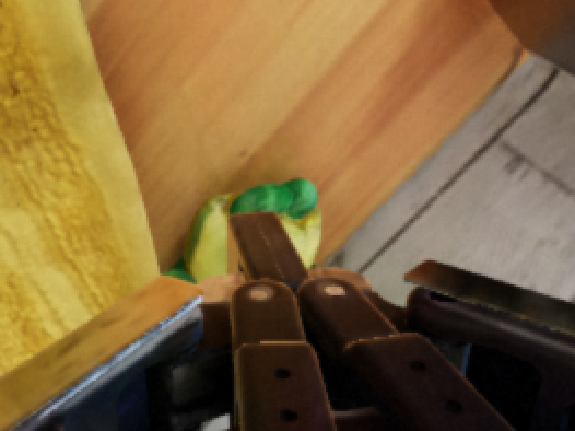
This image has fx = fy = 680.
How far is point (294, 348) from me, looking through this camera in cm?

10 cm.

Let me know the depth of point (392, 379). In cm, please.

10 cm.

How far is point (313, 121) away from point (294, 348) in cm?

11 cm.

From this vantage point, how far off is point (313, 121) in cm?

20 cm.

